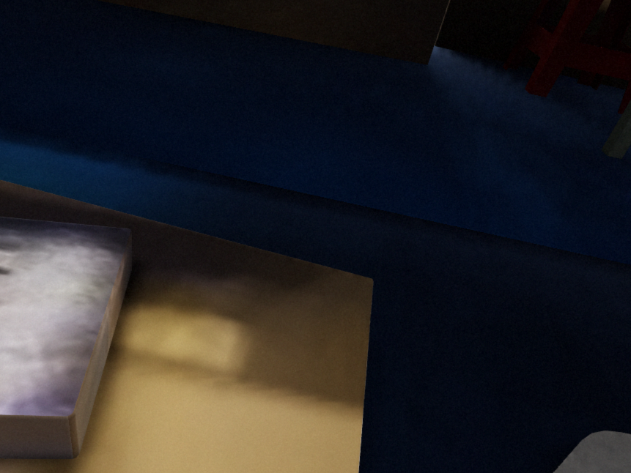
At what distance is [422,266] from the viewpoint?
693mm

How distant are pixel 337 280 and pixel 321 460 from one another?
0.586ft

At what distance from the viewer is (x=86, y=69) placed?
105.8 cm

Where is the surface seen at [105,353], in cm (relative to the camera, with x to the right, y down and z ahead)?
(-14.1, 7.8, 31.6)

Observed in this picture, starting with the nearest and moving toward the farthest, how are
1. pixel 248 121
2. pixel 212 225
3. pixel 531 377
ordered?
pixel 531 377, pixel 212 225, pixel 248 121

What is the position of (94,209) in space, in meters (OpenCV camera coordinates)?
(-0.215, -0.027, 0.457)

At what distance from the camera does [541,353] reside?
59.5 centimetres

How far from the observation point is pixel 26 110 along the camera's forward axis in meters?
0.834

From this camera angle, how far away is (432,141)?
112.2 centimetres

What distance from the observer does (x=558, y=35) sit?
1647 millimetres

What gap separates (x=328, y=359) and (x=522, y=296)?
42.5cm

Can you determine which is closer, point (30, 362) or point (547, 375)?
point (30, 362)

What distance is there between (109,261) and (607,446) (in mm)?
466

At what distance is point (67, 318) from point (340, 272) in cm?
24.2

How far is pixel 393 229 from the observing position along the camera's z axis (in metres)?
0.761

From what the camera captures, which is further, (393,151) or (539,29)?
(539,29)

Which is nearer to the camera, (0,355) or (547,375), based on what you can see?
(0,355)

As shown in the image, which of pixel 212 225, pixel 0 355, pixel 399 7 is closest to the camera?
pixel 0 355

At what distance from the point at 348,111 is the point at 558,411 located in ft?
2.744

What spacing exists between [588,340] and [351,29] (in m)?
1.389

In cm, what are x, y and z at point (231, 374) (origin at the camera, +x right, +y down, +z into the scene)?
(-5.9, 9.7, 33.5)

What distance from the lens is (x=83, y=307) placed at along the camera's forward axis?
0.998ft

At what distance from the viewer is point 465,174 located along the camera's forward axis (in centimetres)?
100.1
